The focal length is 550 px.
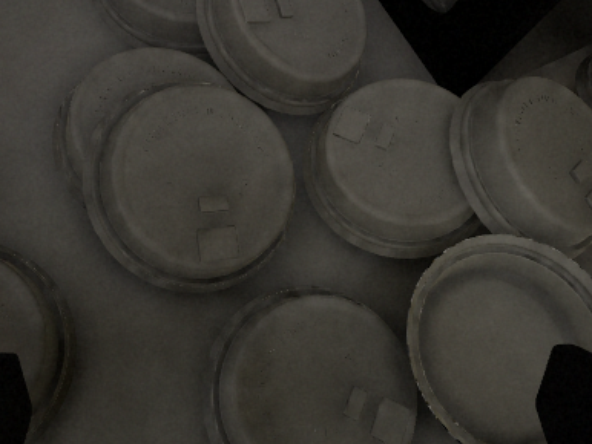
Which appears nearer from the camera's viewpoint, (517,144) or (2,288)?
(2,288)

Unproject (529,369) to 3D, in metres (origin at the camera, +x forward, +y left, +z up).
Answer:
(0.215, -0.089, -0.057)

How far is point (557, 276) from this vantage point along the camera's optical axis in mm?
219

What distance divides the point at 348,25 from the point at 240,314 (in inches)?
5.46

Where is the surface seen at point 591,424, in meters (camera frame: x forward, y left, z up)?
(0.081, -0.042, -0.029)

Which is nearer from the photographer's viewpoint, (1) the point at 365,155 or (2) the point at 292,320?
(2) the point at 292,320

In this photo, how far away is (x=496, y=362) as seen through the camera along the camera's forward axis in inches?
8.39

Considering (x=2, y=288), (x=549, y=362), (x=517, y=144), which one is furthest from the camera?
(x=517, y=144)

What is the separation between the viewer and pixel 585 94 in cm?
29.9

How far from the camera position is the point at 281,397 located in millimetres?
188

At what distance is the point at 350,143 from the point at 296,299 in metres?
0.071

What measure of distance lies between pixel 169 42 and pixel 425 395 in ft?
0.585

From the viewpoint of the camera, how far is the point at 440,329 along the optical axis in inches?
8.42

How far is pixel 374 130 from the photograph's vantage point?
232 millimetres

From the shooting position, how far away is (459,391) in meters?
0.206

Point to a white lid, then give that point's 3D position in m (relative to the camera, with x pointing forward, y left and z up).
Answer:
(296,418), at (0.187, 0.000, -0.068)

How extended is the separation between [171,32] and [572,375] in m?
0.208

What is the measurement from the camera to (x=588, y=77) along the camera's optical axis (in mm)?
300
